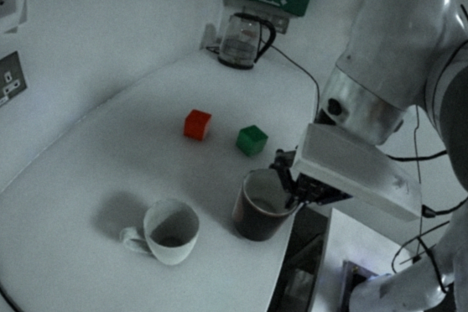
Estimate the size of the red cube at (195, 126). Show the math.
Physical size: about 6.7 cm
Endpoints: (192, 138), (201, 111)
Size in pixels = sqrt((201 - 192)^2 + (138 - 111)^2) = 28 px
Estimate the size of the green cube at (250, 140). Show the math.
Physical size: about 6.8 cm
Endpoints: (241, 151), (260, 130)
Size in pixels = sqrt((260 - 241)^2 + (151 - 130)^2) = 28 px
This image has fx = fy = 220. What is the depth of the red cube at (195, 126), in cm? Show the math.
Depth = focal length * physical size / size in pixels = 220 * 6.7 / 28 = 52.6 cm
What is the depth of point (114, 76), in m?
0.541
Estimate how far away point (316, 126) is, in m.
0.161
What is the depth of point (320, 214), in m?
1.620
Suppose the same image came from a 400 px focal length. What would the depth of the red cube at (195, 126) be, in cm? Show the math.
Depth = focal length * physical size / size in pixels = 400 * 6.7 / 28 = 95.7 cm
